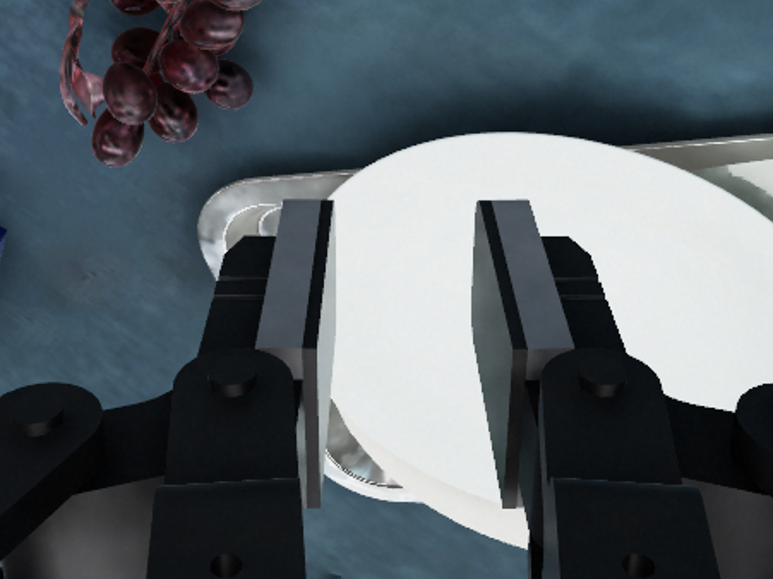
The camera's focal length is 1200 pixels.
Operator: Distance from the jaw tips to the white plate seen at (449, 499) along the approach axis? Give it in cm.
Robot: 26.8 cm
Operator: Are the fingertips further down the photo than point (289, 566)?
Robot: no
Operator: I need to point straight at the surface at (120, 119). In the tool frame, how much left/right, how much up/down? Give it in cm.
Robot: left by 8.5 cm, down by 7.3 cm
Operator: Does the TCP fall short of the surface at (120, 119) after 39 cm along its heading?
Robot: no
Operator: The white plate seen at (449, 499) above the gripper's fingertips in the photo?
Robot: no
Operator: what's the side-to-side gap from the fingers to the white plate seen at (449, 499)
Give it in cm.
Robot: right by 3.0 cm
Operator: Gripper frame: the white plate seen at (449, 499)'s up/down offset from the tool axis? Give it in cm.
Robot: down by 27.6 cm
